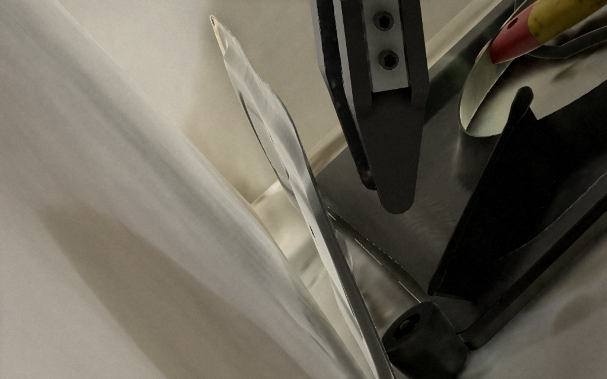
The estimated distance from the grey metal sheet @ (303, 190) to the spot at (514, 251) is 0.061 metres.
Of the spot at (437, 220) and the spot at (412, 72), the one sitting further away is the spot at (437, 220).
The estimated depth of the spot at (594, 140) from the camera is 0.628 metres.
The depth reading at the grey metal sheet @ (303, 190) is 0.593 metres.
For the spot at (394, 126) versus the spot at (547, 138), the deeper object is the spot at (547, 138).
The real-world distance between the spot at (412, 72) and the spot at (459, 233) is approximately 0.069 metres.
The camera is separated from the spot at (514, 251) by 0.597 metres.
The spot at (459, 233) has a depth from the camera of 0.595 metres.
